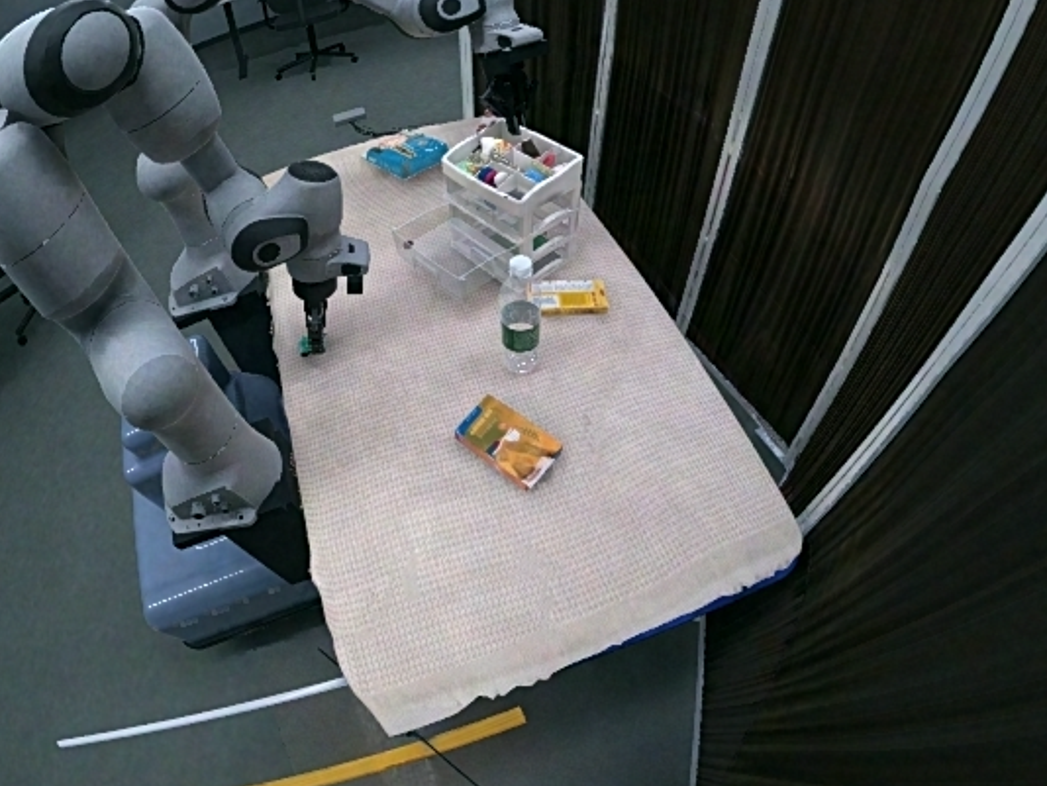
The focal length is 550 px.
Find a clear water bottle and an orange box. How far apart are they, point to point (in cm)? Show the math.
Clear water bottle: pixel (524, 318), depth ≈ 77.8 cm
Orange box: pixel (491, 430), depth ≈ 82.4 cm
Difference in the image plane ≈ 16.9 cm
Depth difference = 82.4 - 77.8 = 4.6 cm
Distance = sqrt(difference in the image plane^2 + depth difference^2) = sqrt(16.9^2 + 4.6^2) = 17.5 cm
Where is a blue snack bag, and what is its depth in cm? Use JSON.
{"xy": [414, 147], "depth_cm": 116.4}
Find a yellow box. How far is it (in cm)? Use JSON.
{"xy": [579, 294], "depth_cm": 97.2}
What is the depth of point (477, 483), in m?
0.81
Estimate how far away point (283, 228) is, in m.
0.61
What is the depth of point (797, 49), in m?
0.80
